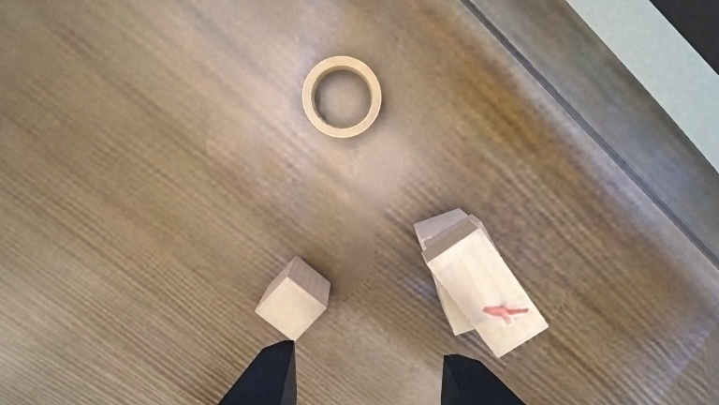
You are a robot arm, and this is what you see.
(1) how far from the wooden ring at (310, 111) are the gripper tips right now
Solution: Around 0.126 m, I'd say.
(2) fingertips to the flat wooden block at (475, 292), forward component along the tool axis only?
Solution: 0.037 m from the fingertips.
(3) up/down in my cam frame to face the flat wooden block at (475, 292)
Solution: Move the hand up.
(4) Is the flat wooden block at (475, 292) sitting left or right of the fingertips?
Solution: The answer is right.
